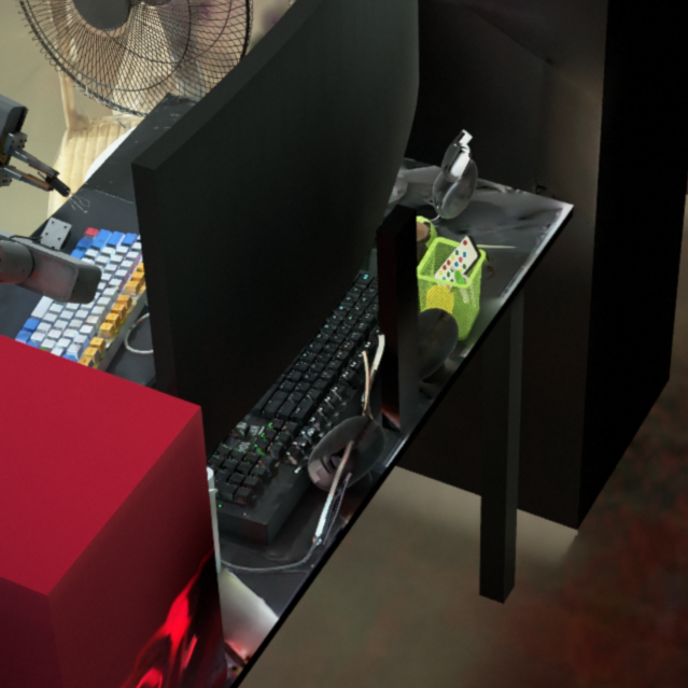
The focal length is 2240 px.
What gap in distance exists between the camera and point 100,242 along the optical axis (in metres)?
2.844

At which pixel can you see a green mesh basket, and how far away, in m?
(464, 316), 2.759 m

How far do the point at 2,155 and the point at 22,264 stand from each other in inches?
16.97

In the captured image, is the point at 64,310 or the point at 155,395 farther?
the point at 64,310

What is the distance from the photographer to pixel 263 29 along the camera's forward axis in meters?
3.569

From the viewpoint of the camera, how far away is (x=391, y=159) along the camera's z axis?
262.8 centimetres

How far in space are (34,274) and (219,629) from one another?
478 mm

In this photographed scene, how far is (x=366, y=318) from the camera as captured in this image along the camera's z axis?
2696 mm

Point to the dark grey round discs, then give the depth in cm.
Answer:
(450, 190), 285.8 cm

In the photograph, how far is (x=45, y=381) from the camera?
83.40 inches

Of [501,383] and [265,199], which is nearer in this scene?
[265,199]

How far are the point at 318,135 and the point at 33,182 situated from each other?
2.057ft

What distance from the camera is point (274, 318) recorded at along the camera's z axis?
2363mm

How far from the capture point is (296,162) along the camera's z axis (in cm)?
229.8

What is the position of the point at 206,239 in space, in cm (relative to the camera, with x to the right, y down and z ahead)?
(-13.4, -10.1, 217.5)

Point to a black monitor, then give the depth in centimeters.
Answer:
[330, 124], 235.0 centimeters

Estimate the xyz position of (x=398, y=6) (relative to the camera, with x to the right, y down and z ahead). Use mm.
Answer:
(63, -384, 2555)

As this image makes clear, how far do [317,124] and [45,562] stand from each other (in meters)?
0.604

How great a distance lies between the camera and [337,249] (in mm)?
2467

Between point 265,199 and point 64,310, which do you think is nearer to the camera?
point 265,199
